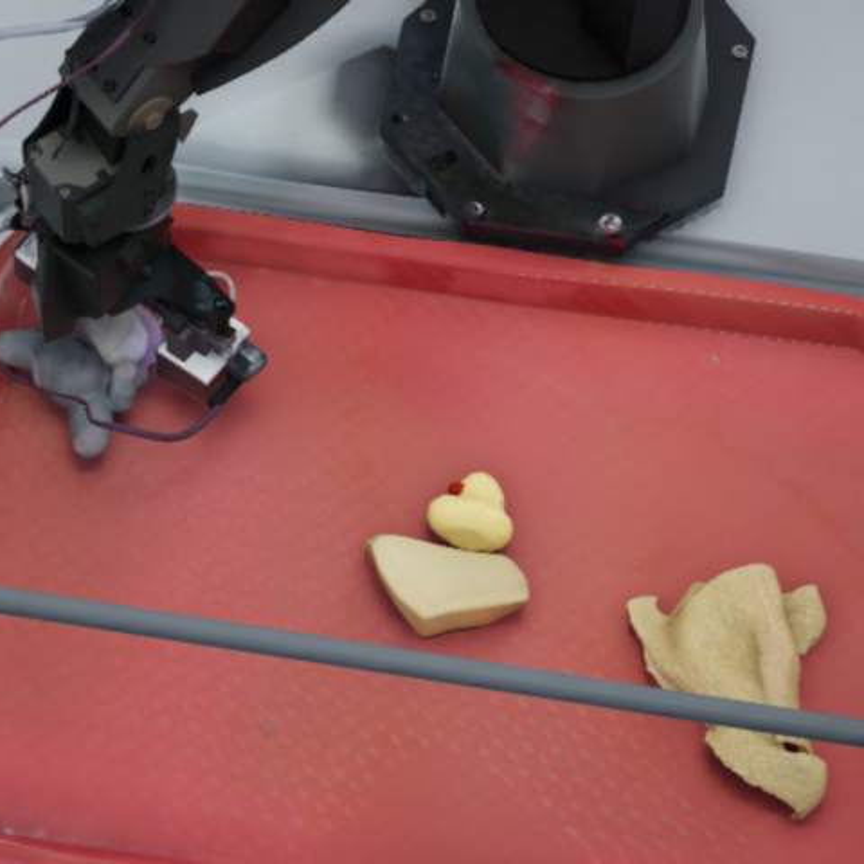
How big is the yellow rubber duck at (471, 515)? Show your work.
True size ≈ 2.9 cm
Edge pixels: (433, 529), (503, 505)
Size in the image = sqrt((503 - 433)^2 + (529 - 505)^2) = 74 px
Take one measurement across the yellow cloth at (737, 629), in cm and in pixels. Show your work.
True size ≈ 7.4 cm
Edge pixels: (628, 613), (816, 642)
Size in the image = sqrt((816 - 628)^2 + (642 - 613)^2) = 190 px
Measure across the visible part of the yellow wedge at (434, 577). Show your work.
True size ≈ 4.1 cm
Edge pixels: (392, 599), (485, 552)
Size in the image = sqrt((485 - 392)^2 + (599 - 552)^2) = 104 px
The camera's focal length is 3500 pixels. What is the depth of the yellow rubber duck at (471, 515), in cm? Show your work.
Depth = focal length * true size / size in the image = 3500 * 2.9 / 74 = 137.2 cm
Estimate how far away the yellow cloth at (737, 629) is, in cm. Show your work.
Depth = focal length * true size / size in the image = 3500 * 7.4 / 190 = 136.3 cm
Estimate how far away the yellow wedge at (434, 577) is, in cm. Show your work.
Depth = focal length * true size / size in the image = 3500 * 4.1 / 104 = 138.0 cm
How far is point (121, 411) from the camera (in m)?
1.404
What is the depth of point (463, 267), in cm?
144.5
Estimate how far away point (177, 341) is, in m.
1.367
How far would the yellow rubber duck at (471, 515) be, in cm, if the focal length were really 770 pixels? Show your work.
Depth = focal length * true size / size in the image = 770 * 2.9 / 74 = 30.2 cm
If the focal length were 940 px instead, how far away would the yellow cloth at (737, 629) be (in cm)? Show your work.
Depth = focal length * true size / size in the image = 940 * 7.4 / 190 = 36.6 cm
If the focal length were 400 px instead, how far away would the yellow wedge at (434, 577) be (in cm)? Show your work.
Depth = focal length * true size / size in the image = 400 * 4.1 / 104 = 15.8 cm
